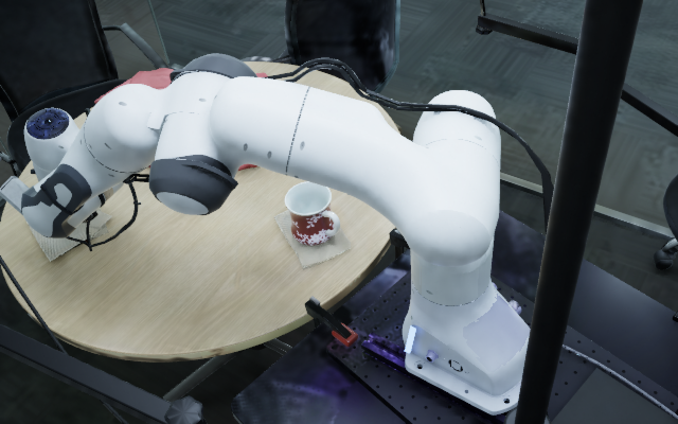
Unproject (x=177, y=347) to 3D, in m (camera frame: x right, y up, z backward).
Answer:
(-0.294, -0.246, -1.258)

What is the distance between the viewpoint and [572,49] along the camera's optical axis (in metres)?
1.289

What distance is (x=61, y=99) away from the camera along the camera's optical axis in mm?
2287

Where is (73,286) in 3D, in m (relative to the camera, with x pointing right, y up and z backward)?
(-0.531, -0.149, -1.384)

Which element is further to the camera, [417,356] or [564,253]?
[417,356]

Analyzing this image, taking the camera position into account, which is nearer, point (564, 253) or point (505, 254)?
point (564, 253)

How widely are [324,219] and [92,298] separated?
48.1cm

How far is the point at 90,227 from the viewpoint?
58.74 inches

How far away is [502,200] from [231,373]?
3.574 ft

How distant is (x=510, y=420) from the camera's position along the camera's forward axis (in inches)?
22.84

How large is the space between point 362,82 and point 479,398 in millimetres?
1318

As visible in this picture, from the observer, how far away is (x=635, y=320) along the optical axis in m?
1.123

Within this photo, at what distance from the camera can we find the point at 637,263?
216.6 centimetres

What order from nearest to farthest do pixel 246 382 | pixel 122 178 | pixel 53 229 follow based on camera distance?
pixel 122 178 < pixel 53 229 < pixel 246 382

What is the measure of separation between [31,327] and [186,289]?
1.155 meters

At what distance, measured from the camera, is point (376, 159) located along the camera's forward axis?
77.8 centimetres

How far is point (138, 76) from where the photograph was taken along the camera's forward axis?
183.6cm

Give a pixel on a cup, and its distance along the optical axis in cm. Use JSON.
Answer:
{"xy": [309, 210], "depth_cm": 142.4}
